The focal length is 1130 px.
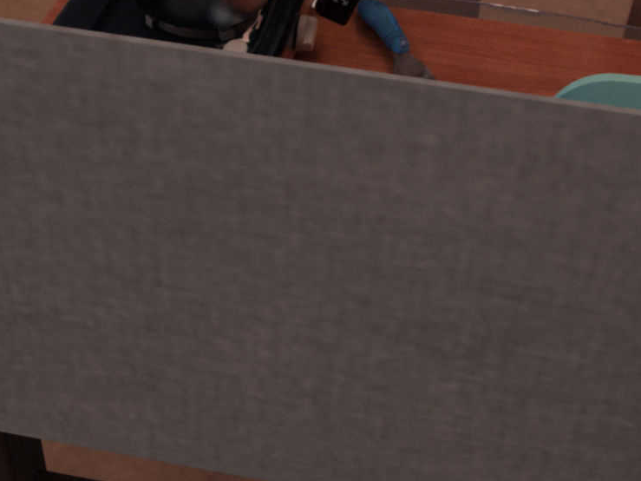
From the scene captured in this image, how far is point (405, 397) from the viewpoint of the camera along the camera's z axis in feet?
2.00

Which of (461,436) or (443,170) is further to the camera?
(461,436)

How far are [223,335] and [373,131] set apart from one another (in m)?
0.16

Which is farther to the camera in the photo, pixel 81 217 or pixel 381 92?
pixel 81 217

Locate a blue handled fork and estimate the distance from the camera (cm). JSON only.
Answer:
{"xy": [394, 37], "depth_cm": 85.4}

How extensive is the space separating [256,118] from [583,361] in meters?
0.21

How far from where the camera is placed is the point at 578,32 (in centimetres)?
90.0

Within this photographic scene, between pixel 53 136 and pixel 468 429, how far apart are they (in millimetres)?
271

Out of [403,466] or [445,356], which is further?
[403,466]

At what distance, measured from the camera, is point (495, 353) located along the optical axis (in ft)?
1.89

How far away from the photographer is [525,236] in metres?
0.52

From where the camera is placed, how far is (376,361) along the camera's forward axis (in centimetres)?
59.7

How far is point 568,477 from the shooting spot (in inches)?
24.77

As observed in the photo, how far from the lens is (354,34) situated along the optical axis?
88.2 cm

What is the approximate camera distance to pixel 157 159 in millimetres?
534

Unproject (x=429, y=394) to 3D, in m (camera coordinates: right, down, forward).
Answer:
(0.059, 0.083, 0.606)

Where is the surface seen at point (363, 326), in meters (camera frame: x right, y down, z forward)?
(0.022, 0.044, 0.581)

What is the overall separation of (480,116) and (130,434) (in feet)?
1.04
